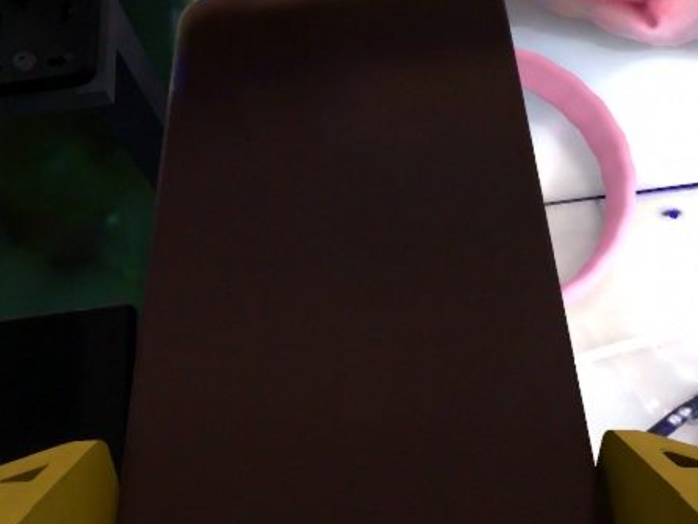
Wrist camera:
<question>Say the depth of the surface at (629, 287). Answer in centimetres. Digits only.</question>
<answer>26.8</answer>
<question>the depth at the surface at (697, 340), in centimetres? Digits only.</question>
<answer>25.7</answer>
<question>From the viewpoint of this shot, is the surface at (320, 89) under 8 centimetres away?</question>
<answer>No</answer>
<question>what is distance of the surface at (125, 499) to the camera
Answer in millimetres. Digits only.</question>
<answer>91</answer>
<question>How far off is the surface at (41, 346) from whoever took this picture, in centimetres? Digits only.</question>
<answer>58.4</answer>
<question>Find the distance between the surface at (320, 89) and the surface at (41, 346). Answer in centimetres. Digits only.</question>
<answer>56.5</answer>
